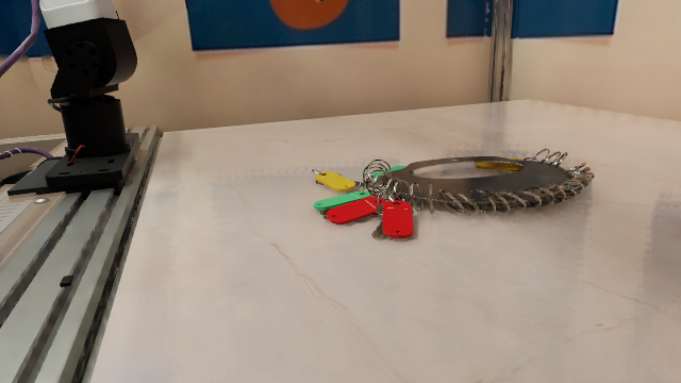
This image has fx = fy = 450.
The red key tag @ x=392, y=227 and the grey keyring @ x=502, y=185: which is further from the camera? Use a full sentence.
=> Ranking the red key tag @ x=392, y=227 and the grey keyring @ x=502, y=185 by depth, the farther comes out as the grey keyring.
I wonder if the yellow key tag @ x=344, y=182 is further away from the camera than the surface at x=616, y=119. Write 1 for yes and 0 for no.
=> 0
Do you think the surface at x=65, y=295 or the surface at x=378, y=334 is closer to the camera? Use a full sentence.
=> When the surface at x=65, y=295 and the surface at x=378, y=334 are compared by distance to the camera, the closer is the surface at x=378, y=334.
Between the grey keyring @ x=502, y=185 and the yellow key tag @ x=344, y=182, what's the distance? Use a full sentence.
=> The real-world distance between the grey keyring @ x=502, y=185 and the yellow key tag @ x=344, y=182 is approximately 14.0 centimetres.
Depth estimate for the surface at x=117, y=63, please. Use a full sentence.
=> The estimated depth of the surface at x=117, y=63 from the camera is 47.8 centimetres.
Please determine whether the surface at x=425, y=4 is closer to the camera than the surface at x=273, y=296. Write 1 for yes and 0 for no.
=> 0
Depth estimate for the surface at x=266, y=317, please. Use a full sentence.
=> The image puts the surface at x=266, y=317 at a depth of 22.7 centimetres.
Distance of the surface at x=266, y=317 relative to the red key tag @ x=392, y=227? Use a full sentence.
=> Measured point to point, the red key tag @ x=392, y=227 and the surface at x=266, y=317 are 12.0 centimetres apart.
